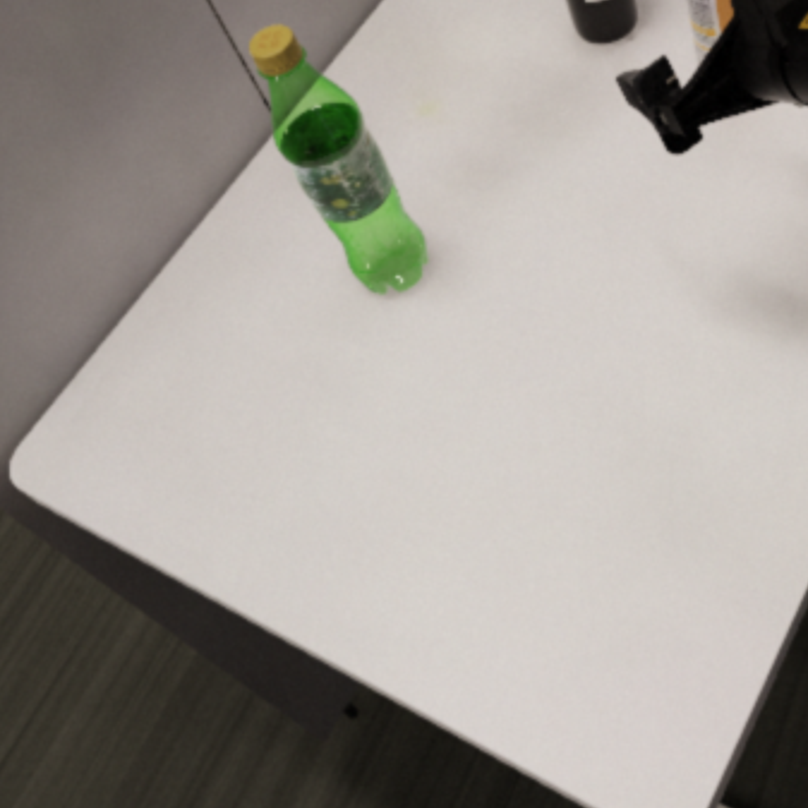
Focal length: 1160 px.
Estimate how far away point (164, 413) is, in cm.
90.8
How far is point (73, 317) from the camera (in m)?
0.938
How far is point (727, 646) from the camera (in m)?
0.705
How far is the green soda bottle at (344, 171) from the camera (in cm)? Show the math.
Actual size ~ 6.2 cm
Opposite edges: (304, 192), (383, 153)
Size in pixels = sqrt((383 - 304)**2 + (192 - 153)**2) = 88 px
Distance = focal length * actual size / size in pixels = 1160 * 6.2 / 88 = 81.7 cm
